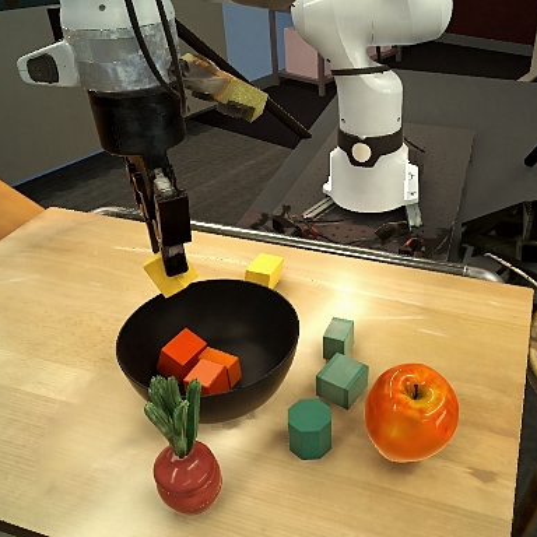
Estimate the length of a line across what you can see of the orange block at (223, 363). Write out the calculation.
Actual span ≈ 4.5 cm
Edges: (206, 348), (240, 378)
Apparent span = √((240 - 206)² + (378 - 348)²) = 45 px
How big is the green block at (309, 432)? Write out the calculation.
Actual span ≈ 5.2 cm
Edges: (309, 398), (309, 460)
Apparent span = 460 - 398 = 62 px
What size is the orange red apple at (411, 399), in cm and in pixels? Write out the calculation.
Actual span ≈ 7.7 cm
Edges: (411, 363), (411, 461)
Apparent span = 461 - 363 = 98 px
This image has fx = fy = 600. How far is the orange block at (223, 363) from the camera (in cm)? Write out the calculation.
Distance from the camera = focal length × actual span / apparent span = 600 × 4.5 / 45 = 60.0 cm
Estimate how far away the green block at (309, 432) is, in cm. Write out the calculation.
Distance from the camera = focal length × actual span / apparent span = 600 × 5.2 / 62 = 50.3 cm
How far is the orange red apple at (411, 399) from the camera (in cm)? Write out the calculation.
Distance from the camera = focal length × actual span / apparent span = 600 × 7.7 / 98 = 47.1 cm
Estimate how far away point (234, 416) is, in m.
0.54
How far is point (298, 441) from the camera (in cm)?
51.6
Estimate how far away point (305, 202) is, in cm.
118.3
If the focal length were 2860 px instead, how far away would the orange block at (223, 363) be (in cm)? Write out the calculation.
Distance from the camera = focal length × actual span / apparent span = 2860 × 4.5 / 45 = 286.0 cm
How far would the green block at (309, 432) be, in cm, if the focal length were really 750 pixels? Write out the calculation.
Distance from the camera = focal length × actual span / apparent span = 750 × 5.2 / 62 = 62.9 cm
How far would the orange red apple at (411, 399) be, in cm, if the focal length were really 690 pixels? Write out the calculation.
Distance from the camera = focal length × actual span / apparent span = 690 × 7.7 / 98 = 54.2 cm
